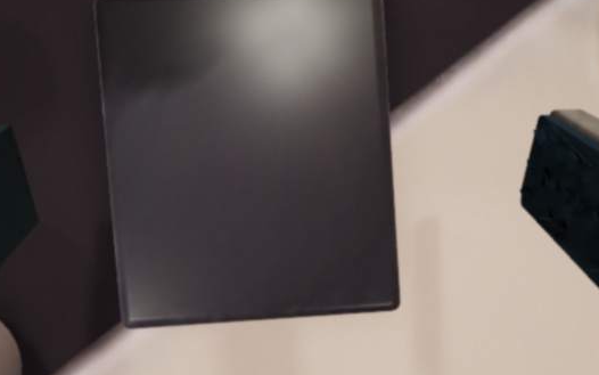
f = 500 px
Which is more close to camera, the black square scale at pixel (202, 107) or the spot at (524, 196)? the spot at (524, 196)
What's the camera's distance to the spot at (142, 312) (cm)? 14.9 cm
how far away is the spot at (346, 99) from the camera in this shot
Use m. 0.151 m
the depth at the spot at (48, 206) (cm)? 16.5 cm
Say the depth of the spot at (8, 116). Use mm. 164 mm
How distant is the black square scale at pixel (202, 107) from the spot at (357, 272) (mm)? 68 mm
